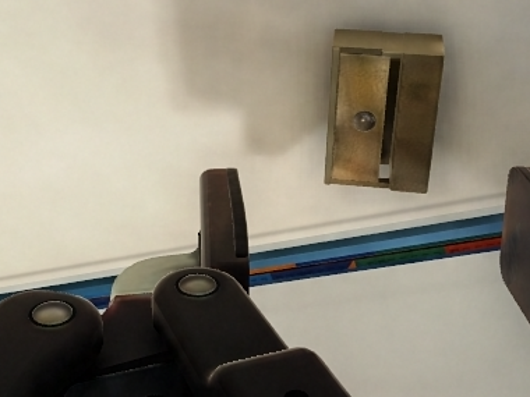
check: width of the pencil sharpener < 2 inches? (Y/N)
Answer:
Y
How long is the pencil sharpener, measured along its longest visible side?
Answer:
around 1.2 inches
